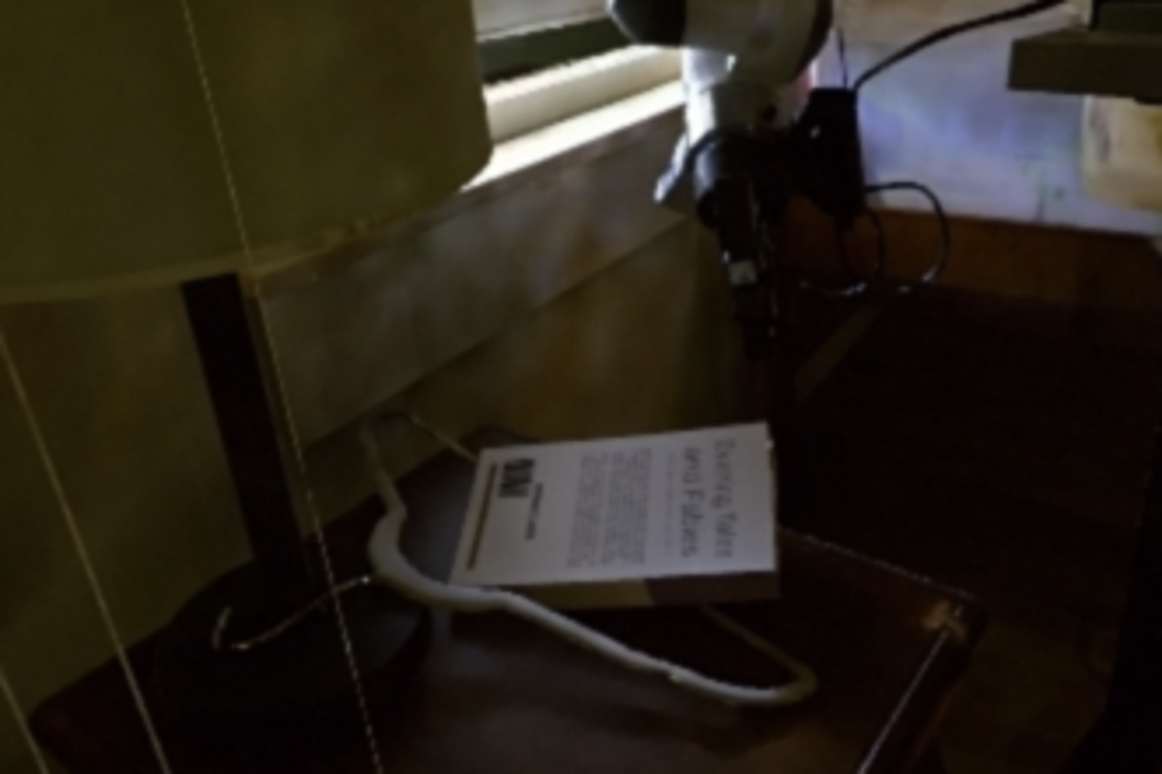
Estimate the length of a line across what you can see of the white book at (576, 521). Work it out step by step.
True size ≈ 19.8 cm
Opposite edges: (462, 527), (776, 511)
Apparent size = √((776 − 462)² + (527 − 511)²) = 314 px
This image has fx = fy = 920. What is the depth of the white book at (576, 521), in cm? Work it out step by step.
Depth = focal length × true size ÷ apparent size = 920 × 19.8 ÷ 314 = 58.0 cm
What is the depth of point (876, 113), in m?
1.15
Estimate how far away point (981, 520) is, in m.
1.45
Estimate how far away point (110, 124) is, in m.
0.29
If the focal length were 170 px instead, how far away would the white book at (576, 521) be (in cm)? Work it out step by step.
Depth = focal length × true size ÷ apparent size = 170 × 19.8 ÷ 314 = 10.7 cm
